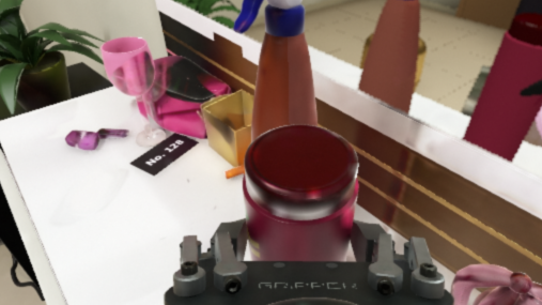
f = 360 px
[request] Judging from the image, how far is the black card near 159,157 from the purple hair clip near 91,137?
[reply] 109 millimetres
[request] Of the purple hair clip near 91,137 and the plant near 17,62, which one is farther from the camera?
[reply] the plant
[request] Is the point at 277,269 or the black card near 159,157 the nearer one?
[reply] the point at 277,269
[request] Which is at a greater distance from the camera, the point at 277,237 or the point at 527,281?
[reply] the point at 527,281
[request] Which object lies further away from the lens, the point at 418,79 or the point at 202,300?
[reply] the point at 418,79
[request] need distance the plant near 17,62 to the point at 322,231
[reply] 863 millimetres
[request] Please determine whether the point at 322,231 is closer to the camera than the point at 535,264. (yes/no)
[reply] yes
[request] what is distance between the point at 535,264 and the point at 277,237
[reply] 238 millimetres
